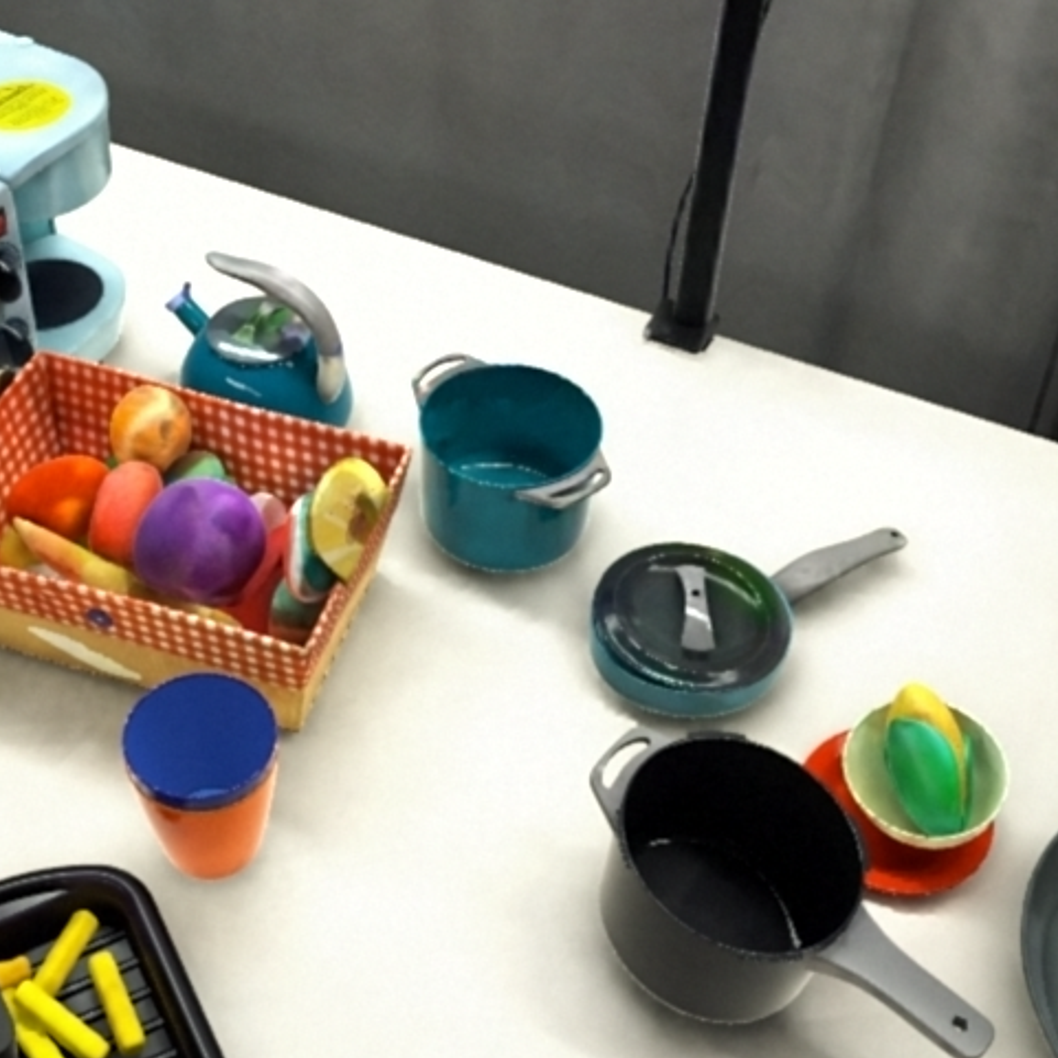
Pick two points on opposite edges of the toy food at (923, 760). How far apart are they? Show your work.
True span ≈ 4.2 cm
Edge pixels: (886, 764), (971, 755)
Span in the image = √((971 - 886)² + (764 - 755)²) = 85 px
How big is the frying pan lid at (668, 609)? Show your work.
True span ≈ 11.2 cm
Edge pixels: (596, 585), (787, 648)
Span in the image = √((787 - 596)² + (648 - 585)²) = 201 px
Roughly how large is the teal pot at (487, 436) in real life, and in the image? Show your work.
True span ≈ 13.5 cm
Edge pixels: (506, 362), (521, 571)
Span in the image = √((521 - 506)² + (571 - 362)²) = 210 px
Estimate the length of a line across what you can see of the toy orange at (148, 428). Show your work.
True span ≈ 4.9 cm
Edge pixels: (112, 420), (191, 438)
Span in the image = √((191 - 112)² + (438 - 420)²) = 81 px
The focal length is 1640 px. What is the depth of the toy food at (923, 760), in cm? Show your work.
Distance from the camera = focal length × true span / span in the image = 1640 × 4.2 / 85 = 81.0 cm
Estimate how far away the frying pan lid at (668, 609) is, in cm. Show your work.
Distance from the camera = focal length × true span / span in the image = 1640 × 11.2 / 201 = 91.4 cm
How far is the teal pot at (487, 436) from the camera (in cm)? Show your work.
Distance from the camera = focal length × true span / span in the image = 1640 × 13.5 / 210 = 105.4 cm
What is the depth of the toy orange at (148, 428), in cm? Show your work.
Distance from the camera = focal length × true span / span in the image = 1640 × 4.9 / 81 = 99.2 cm
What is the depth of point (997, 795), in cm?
83.8
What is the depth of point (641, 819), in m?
0.837
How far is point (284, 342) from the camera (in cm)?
107.6
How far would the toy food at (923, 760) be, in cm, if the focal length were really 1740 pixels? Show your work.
Distance from the camera = focal length × true span / span in the image = 1740 × 4.2 / 85 = 86.0 cm
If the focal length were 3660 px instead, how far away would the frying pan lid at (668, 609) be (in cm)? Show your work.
Distance from the camera = focal length × true span / span in the image = 3660 × 11.2 / 201 = 203.9 cm
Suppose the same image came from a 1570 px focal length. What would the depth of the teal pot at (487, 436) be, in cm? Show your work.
Distance from the camera = focal length × true span / span in the image = 1570 × 13.5 / 210 = 100.9 cm
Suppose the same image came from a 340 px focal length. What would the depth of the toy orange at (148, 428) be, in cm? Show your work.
Distance from the camera = focal length × true span / span in the image = 340 × 4.9 / 81 = 20.6 cm
